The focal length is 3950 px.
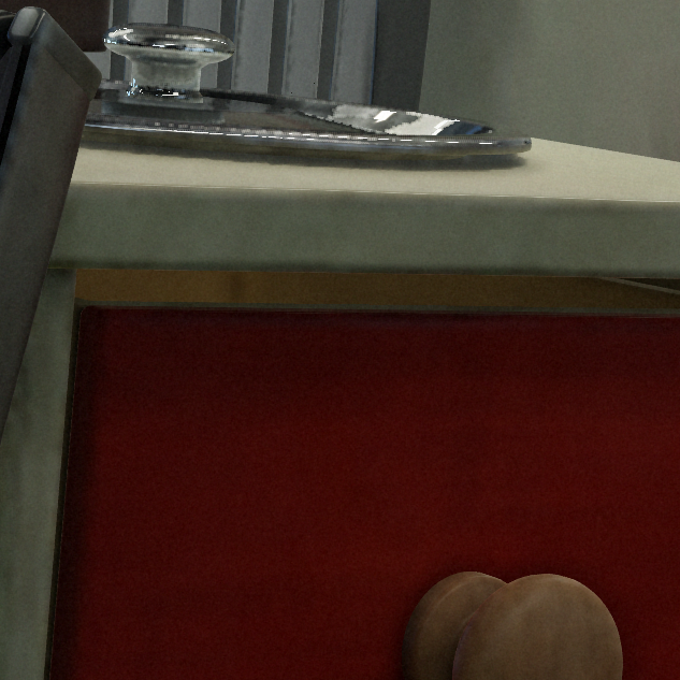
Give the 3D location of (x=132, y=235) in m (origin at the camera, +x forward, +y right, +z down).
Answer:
(0.432, -0.023, -0.011)

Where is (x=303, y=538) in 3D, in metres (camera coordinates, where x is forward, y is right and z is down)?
(0.460, -0.004, 0.023)

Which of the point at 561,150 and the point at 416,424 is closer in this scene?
the point at 416,424

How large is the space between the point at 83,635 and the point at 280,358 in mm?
40

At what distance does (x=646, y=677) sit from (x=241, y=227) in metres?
0.092

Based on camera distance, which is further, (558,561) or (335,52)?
(335,52)

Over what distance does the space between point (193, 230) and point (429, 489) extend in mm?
52

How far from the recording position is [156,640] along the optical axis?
449mm

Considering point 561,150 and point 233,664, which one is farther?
point 561,150

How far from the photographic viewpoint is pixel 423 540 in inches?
18.53

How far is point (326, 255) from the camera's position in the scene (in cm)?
44.8

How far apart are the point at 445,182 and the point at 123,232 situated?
5.8 centimetres

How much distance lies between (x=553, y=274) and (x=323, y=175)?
0.030 meters

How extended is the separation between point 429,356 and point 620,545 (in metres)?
0.040

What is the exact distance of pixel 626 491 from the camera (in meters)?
0.489

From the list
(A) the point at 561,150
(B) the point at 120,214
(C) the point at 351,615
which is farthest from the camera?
(A) the point at 561,150

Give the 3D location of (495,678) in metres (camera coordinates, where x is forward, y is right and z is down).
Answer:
(0.456, 0.018, 0.039)

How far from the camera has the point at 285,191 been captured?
0.444 metres

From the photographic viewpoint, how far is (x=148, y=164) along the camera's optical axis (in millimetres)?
460

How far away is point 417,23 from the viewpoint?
1033 millimetres

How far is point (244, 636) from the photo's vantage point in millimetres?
457

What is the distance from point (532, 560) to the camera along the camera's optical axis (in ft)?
1.579

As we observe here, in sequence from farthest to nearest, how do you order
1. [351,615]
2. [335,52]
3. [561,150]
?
1. [335,52]
2. [561,150]
3. [351,615]
